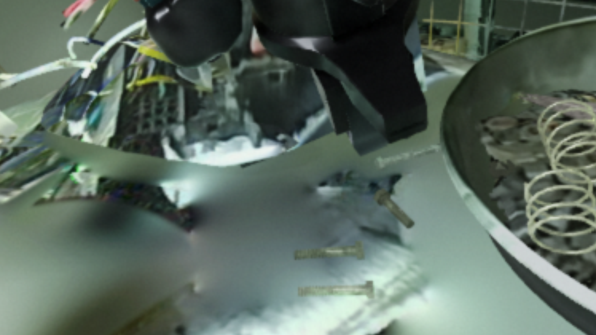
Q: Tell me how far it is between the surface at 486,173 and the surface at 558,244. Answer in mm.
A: 72mm or so.
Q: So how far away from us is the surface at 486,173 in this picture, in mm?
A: I'd say 281mm.
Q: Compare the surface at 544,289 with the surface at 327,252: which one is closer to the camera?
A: The surface at 544,289, it seems.
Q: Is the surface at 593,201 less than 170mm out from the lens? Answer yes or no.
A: No
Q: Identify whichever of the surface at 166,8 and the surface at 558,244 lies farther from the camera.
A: The surface at 558,244, it's more distant.
